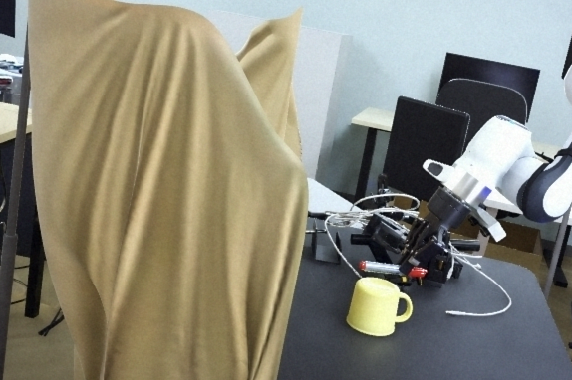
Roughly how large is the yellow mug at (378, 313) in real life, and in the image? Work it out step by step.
True size ≈ 11.1 cm
Opposite edges: (373, 336), (387, 281)
Apparent size = sqrt((387 - 373)^2 + (336 - 281)^2) = 57 px
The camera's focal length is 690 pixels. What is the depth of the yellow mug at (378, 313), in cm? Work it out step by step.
Depth = focal length * true size / apparent size = 690 * 11.1 / 57 = 134.4 cm
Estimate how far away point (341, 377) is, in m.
1.131
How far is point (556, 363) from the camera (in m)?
1.331
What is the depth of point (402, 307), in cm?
146.0
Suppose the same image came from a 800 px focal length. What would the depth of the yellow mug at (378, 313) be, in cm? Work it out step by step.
Depth = focal length * true size / apparent size = 800 * 11.1 / 57 = 155.8 cm
